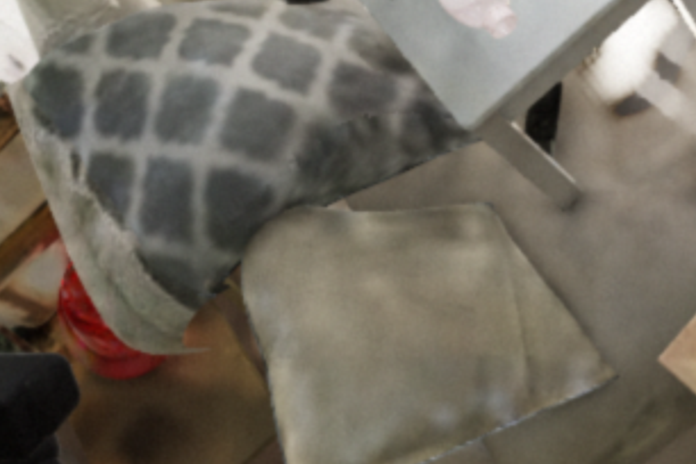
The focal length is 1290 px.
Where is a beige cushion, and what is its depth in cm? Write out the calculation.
Location: (355, 369)
Edges: (264, 362), (550, 290)
Size in pixels = √((550 − 264)² + (362 − 290)²) = 295 px
Actual size ≈ 31.1 cm
Depth = focal length × actual size / size in pixels = 1290 × 31.1 / 295 = 136.0 cm
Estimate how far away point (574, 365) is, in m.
1.311
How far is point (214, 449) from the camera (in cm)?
165.4
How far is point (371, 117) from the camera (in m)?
1.404
